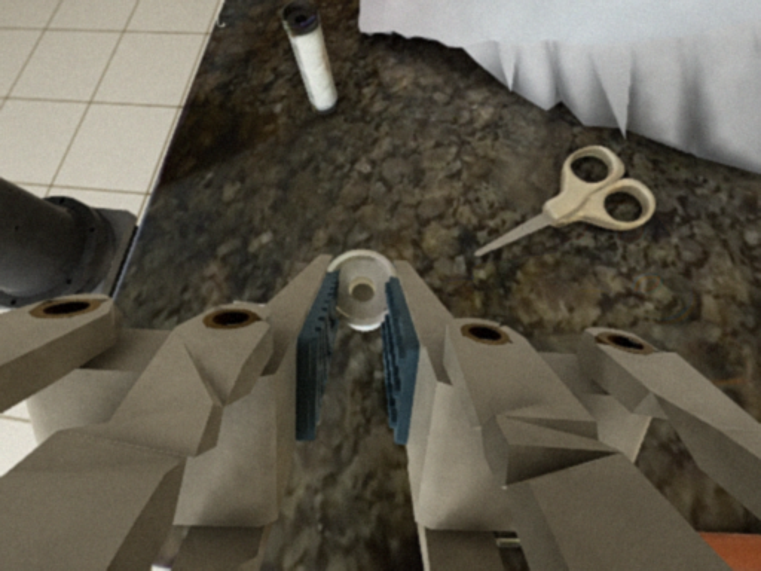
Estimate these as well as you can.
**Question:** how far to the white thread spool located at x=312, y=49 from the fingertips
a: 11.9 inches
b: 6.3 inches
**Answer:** b

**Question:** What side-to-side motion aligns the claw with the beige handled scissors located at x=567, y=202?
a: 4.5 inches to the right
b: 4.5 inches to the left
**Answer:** a

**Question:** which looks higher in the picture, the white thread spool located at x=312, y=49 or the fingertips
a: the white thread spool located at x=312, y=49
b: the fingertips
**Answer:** a

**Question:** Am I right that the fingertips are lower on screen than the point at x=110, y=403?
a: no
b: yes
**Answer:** a

